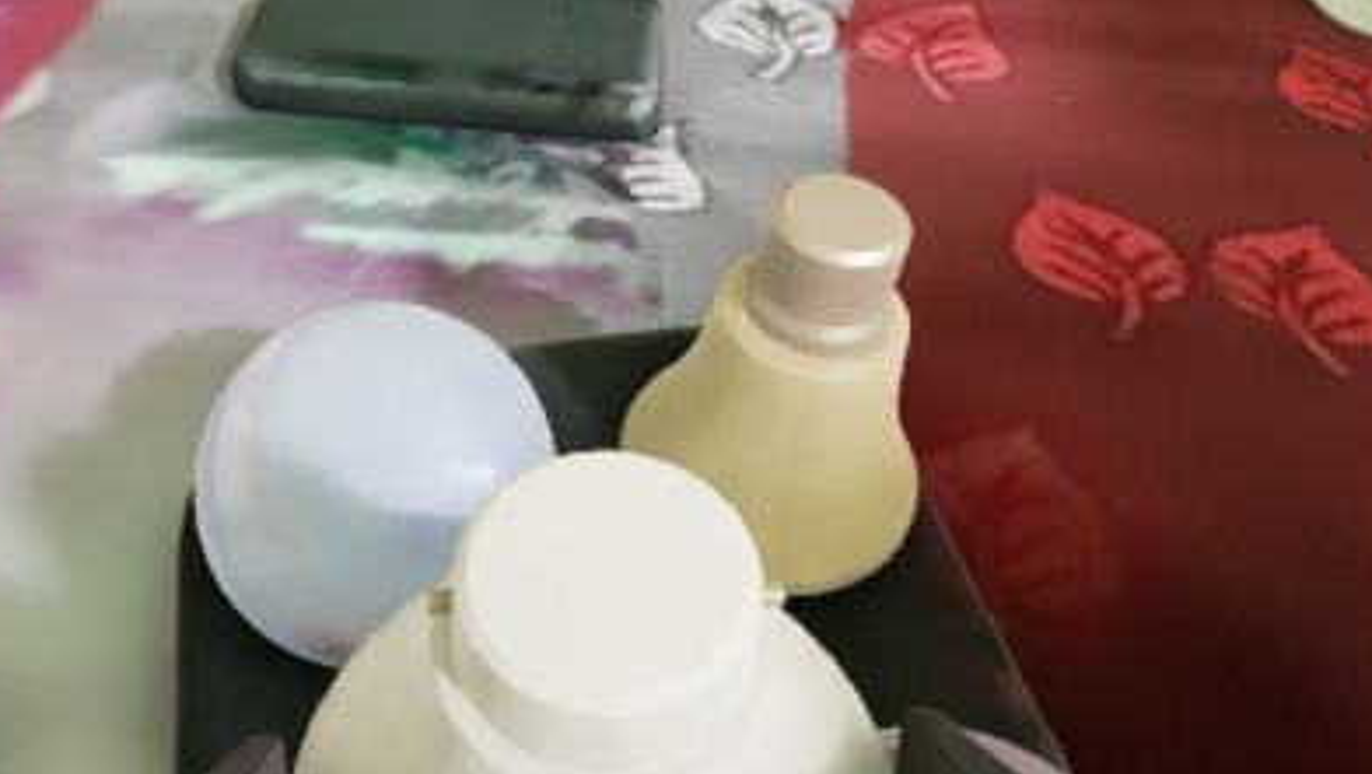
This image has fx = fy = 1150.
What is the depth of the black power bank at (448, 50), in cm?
33.8
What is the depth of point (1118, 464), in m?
0.267
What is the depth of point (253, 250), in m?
0.295
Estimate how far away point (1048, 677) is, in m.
0.227
